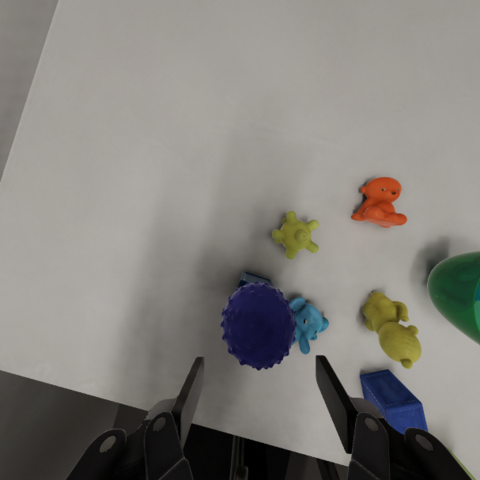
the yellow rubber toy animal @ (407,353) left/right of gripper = right
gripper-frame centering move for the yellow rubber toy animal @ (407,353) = 7.4 inches right, 2.0 inches down
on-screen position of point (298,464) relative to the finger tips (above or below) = below
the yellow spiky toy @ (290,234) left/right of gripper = right
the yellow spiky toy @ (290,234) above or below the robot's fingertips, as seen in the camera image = above
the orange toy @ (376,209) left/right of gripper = right
